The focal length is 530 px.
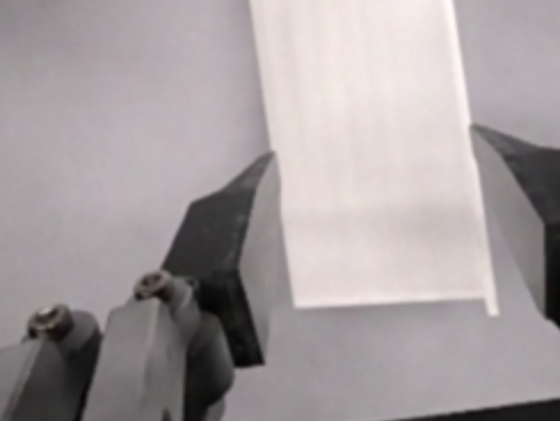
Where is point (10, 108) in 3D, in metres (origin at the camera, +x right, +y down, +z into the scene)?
(-0.080, -0.034, 0.174)

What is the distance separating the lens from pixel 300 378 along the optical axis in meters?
0.176

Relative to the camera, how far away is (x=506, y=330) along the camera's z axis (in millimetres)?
163

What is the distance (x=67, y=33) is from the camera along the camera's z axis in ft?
0.549

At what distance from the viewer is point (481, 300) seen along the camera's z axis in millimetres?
163

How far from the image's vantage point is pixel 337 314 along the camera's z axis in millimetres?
170

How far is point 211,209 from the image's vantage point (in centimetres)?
10.6

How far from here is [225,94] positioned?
0.163 metres

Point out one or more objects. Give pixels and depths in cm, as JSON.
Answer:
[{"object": "plastic divider", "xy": [378, 195], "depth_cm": 13.8}]

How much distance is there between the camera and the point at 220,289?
0.088m
